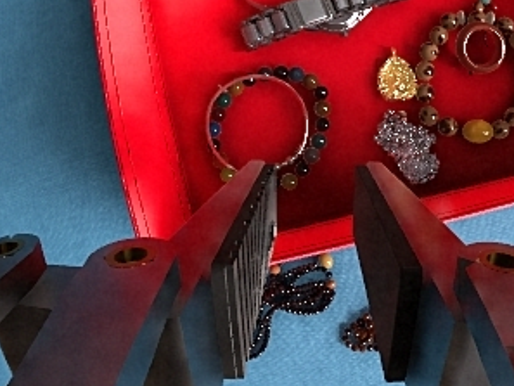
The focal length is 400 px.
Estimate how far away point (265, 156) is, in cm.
20.6
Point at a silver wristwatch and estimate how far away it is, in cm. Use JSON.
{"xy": [308, 12], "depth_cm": 17.9}
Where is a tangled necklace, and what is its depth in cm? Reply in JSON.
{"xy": [409, 146], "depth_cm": 19.7}
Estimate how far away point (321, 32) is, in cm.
19.2
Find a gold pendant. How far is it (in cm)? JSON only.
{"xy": [391, 80], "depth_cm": 19.5}
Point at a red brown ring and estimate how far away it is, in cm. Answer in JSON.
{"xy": [459, 45], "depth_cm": 18.4}
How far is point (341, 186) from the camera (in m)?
0.21
